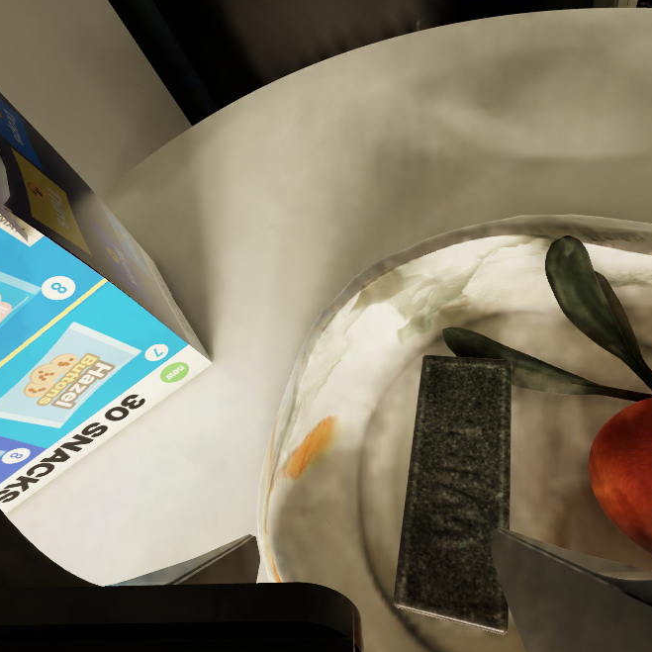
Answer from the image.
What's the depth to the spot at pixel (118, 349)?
About 308 millimeters
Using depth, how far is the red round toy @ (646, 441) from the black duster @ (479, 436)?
About 69 millimeters
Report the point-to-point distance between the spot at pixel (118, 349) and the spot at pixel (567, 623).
About 287 millimeters
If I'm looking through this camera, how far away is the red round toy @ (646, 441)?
About 192 millimeters
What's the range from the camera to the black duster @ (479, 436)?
About 232 millimeters
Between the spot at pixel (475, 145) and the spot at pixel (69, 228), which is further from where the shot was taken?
The spot at pixel (475, 145)
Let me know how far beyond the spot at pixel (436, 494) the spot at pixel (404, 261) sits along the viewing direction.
About 37 millimeters
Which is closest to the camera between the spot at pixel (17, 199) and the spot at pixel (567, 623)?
The spot at pixel (567, 623)
